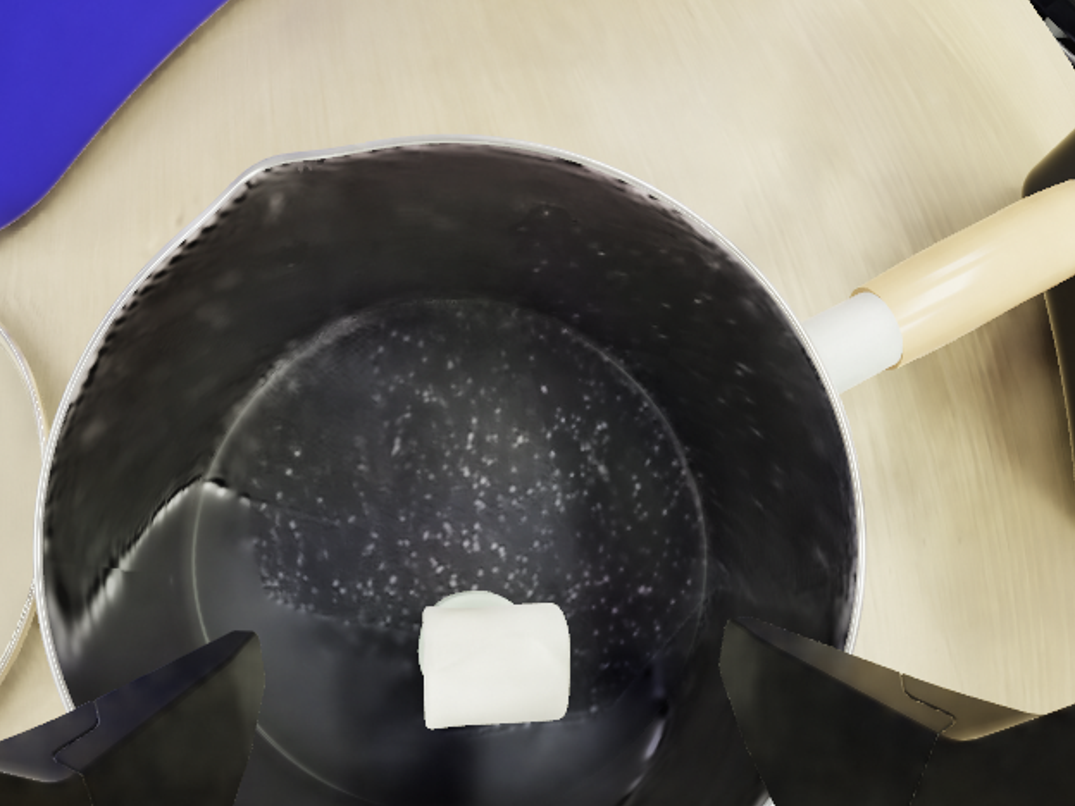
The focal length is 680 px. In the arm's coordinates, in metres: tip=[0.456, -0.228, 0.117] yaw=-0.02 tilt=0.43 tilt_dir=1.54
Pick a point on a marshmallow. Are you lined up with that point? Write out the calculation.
Marshmallow: pixel (484, 650)
Where the gripper would land: (486, 646)
Error right in the picture: about 0.000 m
Error up in the picture: about -0.001 m
Picture right, in the arm's axes = (cos(yaw), sin(yaw)) = (cos(-0.02), sin(-0.02)) = (1.000, -0.020)
Picture up, in the arm's axes = (-sin(yaw), cos(yaw)) = (0.020, 1.000)
Move = error right * picture right + error up * picture up = 0.000 * (1.000, -0.020) + (-0.001) * (0.020, 1.000) = (0.000, -0.001) m
New position = tip + move = (0.456, -0.228) + (0.000, -0.001) = (0.456, -0.229) m
Distance to move = sqrt(0.000^2 + (-0.001)^2) = 0.001 m
Lined up (within 0.02 m)? 0.001 < 0.02, so yes
